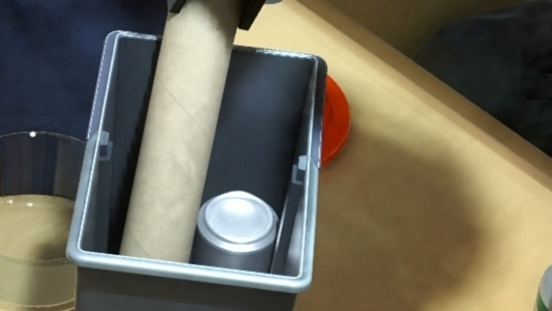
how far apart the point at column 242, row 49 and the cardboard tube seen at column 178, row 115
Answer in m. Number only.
0.09
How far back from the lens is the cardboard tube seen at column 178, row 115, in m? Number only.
1.51
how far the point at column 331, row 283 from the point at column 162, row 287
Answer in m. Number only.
0.50
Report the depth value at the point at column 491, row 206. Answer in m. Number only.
2.01
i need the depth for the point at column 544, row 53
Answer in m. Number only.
2.42
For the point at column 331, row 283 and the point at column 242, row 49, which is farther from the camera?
point at column 331, row 283
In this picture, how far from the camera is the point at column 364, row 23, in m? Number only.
2.41
